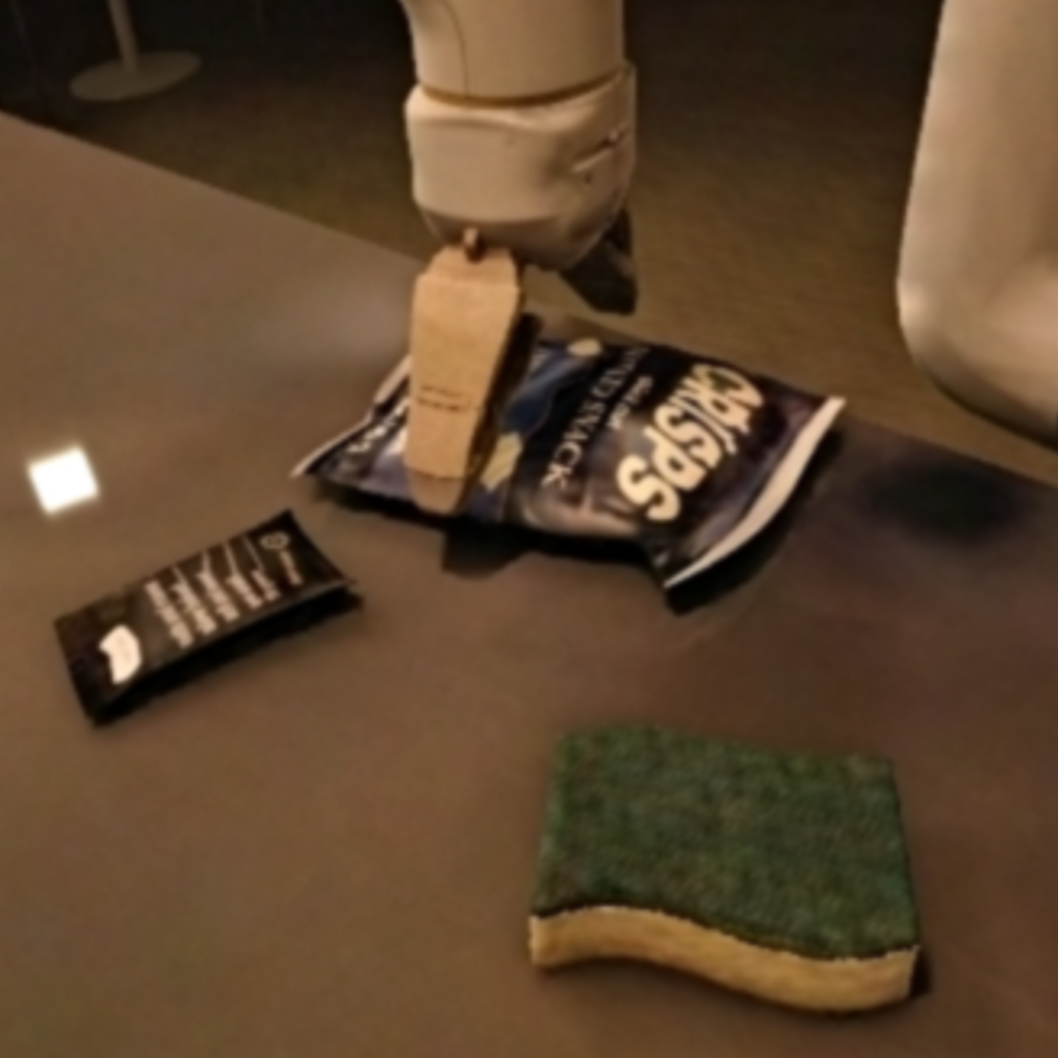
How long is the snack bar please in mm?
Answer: 117 mm
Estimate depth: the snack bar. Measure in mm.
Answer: 510 mm
